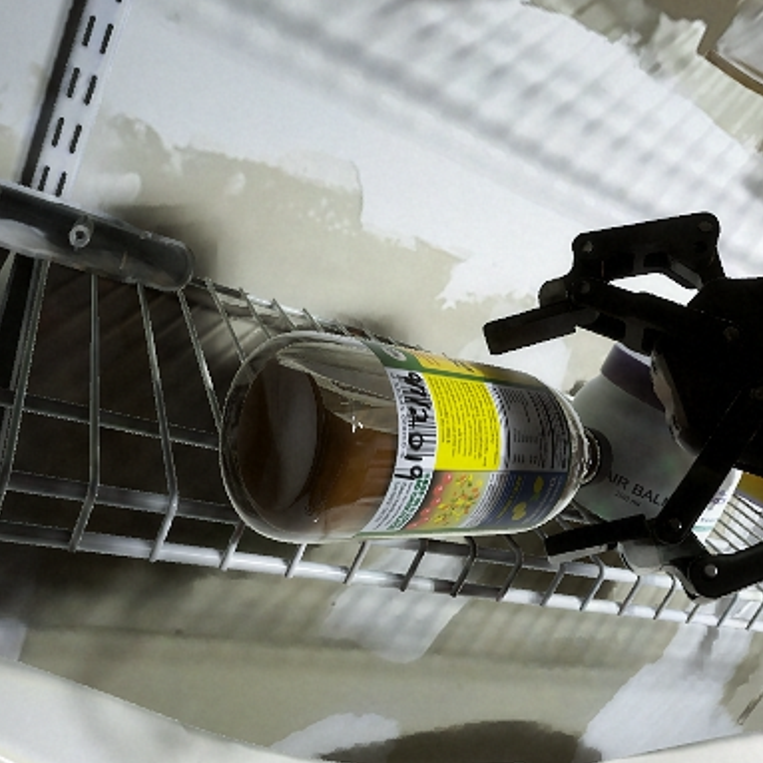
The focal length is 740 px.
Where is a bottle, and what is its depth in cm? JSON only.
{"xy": [345, 437], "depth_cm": 21.6}
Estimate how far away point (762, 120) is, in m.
0.681
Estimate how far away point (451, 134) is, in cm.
57.4
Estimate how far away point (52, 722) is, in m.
0.356
